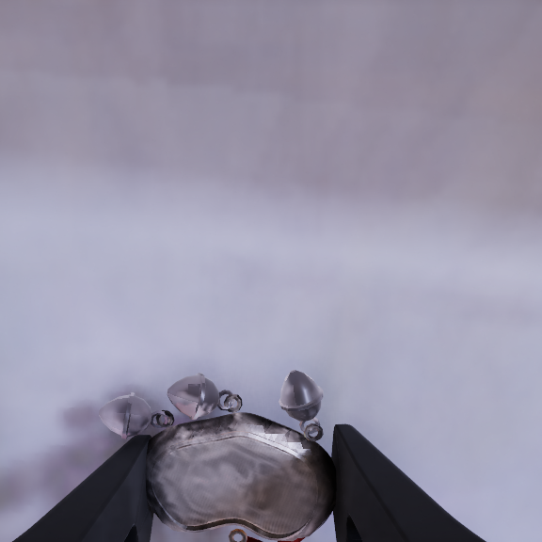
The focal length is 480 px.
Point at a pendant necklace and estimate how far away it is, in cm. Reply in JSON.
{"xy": [253, 477], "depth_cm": 8.1}
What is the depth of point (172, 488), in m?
0.082
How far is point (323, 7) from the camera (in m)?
0.099
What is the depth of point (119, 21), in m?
0.100
